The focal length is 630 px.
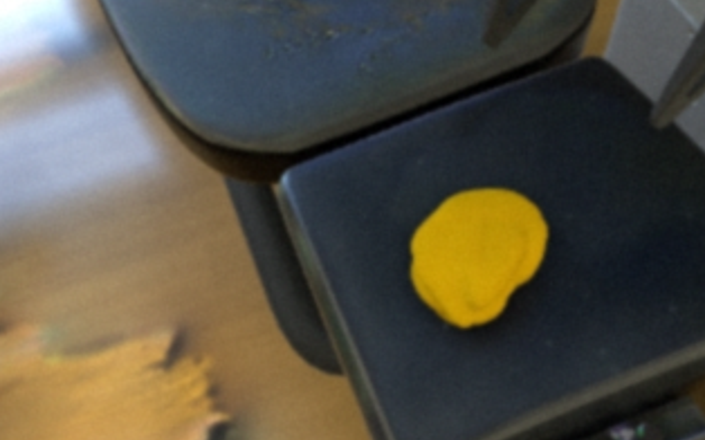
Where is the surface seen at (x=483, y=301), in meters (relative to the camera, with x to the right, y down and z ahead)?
(0.062, 0.039, 0.304)

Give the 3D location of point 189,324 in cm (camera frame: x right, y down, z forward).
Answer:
(-22.2, 14.3, 84.8)

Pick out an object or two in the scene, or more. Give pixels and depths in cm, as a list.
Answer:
- yellow cloth [456,245]: 32.2 cm

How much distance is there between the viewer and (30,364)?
83.8cm

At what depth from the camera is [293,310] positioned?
62.0cm

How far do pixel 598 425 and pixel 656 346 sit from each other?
0.046 m

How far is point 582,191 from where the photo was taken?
1.179 feet

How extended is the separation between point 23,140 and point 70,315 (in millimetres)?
382

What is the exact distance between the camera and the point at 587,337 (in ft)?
1.008

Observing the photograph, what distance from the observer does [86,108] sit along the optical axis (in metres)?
1.106

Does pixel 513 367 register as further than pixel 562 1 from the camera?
No

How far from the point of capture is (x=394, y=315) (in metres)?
0.328

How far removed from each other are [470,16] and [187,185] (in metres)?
0.631

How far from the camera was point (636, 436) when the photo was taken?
32.4 centimetres

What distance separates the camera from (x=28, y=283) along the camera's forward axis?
912 mm

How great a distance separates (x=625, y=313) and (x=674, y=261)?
4.2 centimetres
